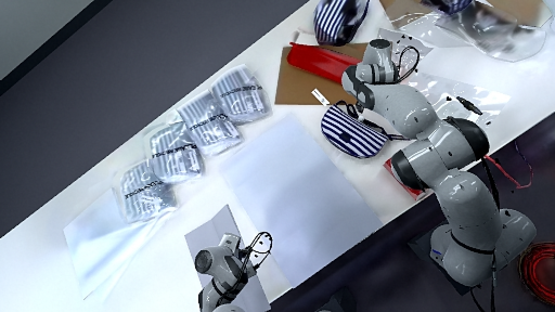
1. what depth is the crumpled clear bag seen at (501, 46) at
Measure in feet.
4.0
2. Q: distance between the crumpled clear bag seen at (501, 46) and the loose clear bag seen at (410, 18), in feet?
1.3
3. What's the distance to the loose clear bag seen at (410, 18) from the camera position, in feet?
4.5
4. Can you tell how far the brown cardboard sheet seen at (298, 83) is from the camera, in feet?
4.8
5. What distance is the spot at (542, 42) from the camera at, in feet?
3.9
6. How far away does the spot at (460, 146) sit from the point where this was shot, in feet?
2.1
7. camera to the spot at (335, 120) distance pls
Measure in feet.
4.2
